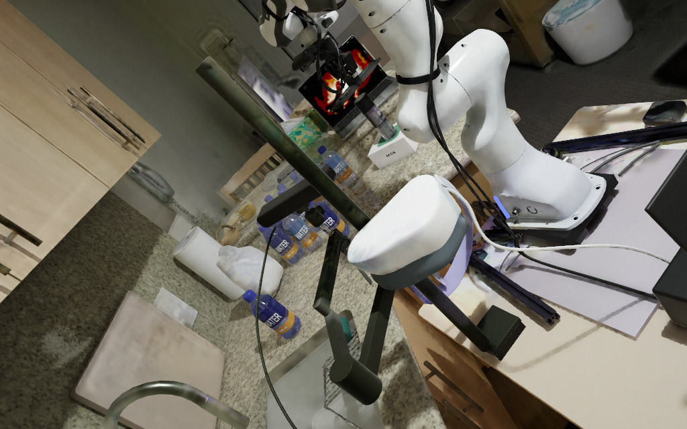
Of the two, the trash bin at [604, 33] and the wooden chair at [251, 164], which is closest to the camera?
A) the trash bin
B) the wooden chair
B) the wooden chair
Which object lies further away from the lens, point [1, 399] or the wall cupboard door at [54, 116]?
A) point [1, 399]
B) the wall cupboard door at [54, 116]
B) the wall cupboard door at [54, 116]
What's farther from the viewpoint: point [468, 153] or point [341, 263]?
A) point [341, 263]
B) point [468, 153]
A) point [341, 263]
